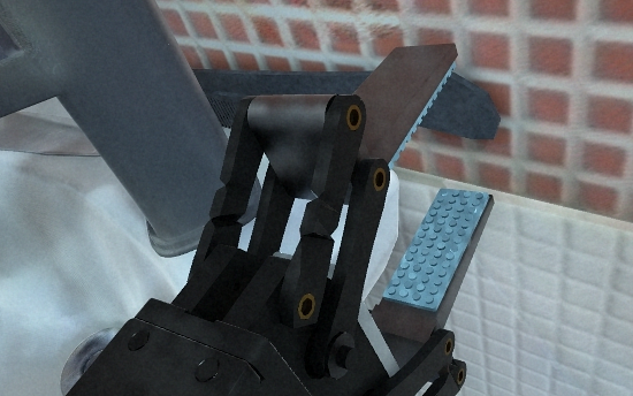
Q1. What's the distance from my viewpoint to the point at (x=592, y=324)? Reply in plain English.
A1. Approximately 28.0 cm.

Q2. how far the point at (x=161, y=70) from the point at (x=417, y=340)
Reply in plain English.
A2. Looks like 14.1 cm.

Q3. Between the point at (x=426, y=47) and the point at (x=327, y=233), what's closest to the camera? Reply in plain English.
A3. I'd say the point at (x=327, y=233).

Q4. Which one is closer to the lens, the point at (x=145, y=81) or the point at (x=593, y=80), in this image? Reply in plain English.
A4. The point at (x=593, y=80) sits closer.

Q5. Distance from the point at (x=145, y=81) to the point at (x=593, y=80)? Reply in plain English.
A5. approx 16.5 cm

